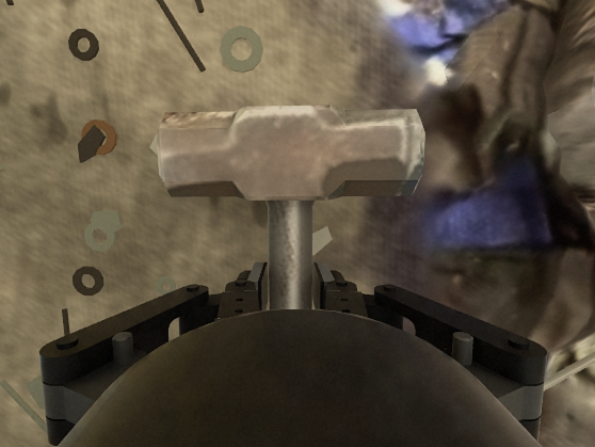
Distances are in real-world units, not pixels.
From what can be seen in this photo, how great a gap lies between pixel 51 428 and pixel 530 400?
0.395ft

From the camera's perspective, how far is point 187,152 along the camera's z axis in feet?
0.447

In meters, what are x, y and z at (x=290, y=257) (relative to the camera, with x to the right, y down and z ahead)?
(-0.003, 0.015, 0.152)

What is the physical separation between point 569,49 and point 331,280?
0.571 feet

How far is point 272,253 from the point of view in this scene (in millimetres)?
156

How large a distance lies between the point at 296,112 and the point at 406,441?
0.407 ft

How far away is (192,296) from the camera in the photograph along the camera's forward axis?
0.121 m

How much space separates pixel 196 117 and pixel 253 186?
0.038 meters

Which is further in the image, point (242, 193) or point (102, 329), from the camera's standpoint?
point (242, 193)

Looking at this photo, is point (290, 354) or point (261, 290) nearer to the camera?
point (290, 354)

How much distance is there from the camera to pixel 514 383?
8.5 cm

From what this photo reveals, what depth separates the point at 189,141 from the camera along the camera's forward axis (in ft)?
0.445

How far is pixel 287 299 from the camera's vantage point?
15.6 cm

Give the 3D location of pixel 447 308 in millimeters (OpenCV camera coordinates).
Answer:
(50, 28, 112)

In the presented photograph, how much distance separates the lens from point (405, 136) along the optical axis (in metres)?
0.134

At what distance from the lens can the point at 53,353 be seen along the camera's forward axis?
3.18 inches

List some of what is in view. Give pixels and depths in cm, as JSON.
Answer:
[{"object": "sledgehammer", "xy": [340, 162], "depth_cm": 13.6}]
